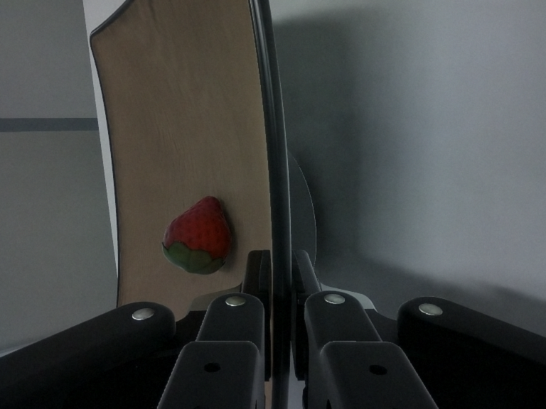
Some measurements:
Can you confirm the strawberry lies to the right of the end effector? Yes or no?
No
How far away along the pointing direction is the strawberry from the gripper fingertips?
About 5.3 cm
